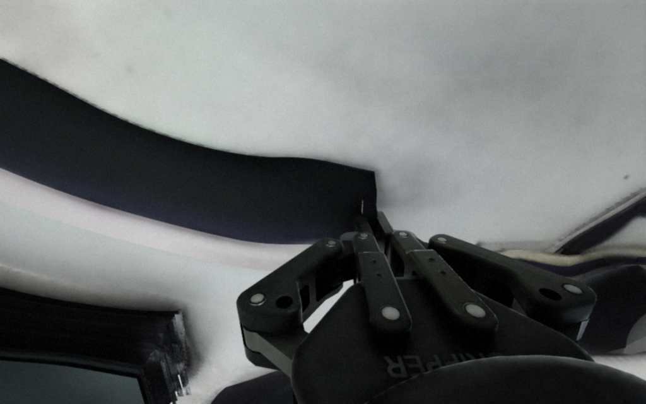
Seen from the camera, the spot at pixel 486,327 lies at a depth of 64 mm.
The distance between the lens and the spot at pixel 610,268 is 195 mm.
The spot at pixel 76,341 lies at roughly 166 mm from the camera.
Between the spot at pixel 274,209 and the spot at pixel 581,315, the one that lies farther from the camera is the spot at pixel 274,209.
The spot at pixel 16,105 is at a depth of 154 mm.
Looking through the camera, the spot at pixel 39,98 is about 153 mm away.
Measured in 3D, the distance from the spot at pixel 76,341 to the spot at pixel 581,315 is 285 mm.
